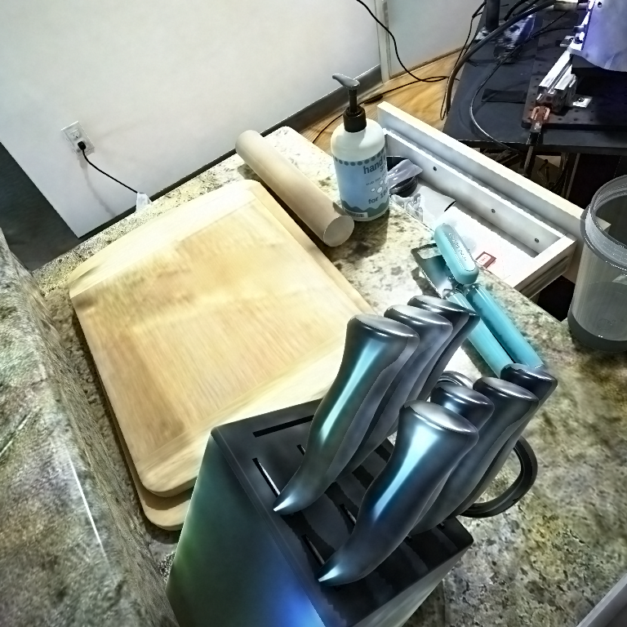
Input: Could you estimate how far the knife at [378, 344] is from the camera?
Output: 18.9 centimeters
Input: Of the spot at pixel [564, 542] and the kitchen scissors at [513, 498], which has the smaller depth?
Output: the kitchen scissors at [513, 498]
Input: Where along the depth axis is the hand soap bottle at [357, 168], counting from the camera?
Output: 61.1 centimeters
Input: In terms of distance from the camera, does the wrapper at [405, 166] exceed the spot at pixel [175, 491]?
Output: yes
